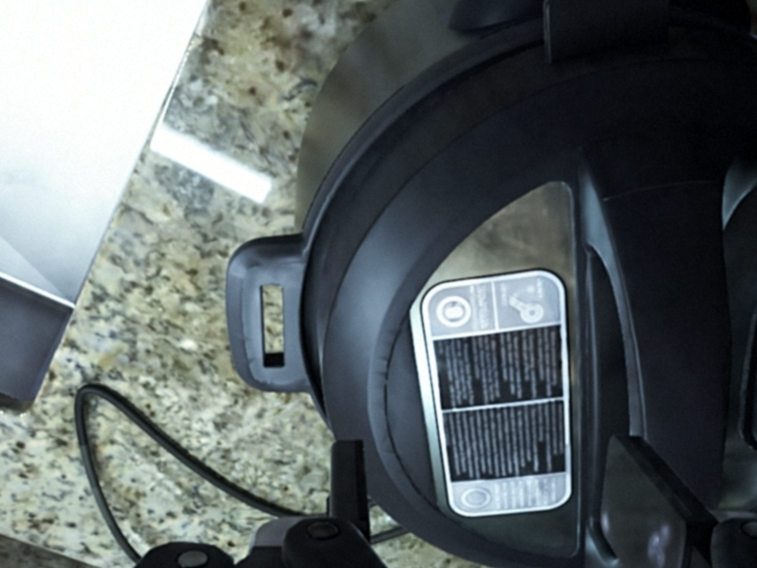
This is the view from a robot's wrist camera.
(1) I need to know which of the spot at (535, 110) and the spot at (663, 364) is closer to the gripper fingertips.
Solution: the spot at (663, 364)
(2) Distance of the spot at (543, 478) from the gripper fingertips?
Solution: approximately 0.158 m
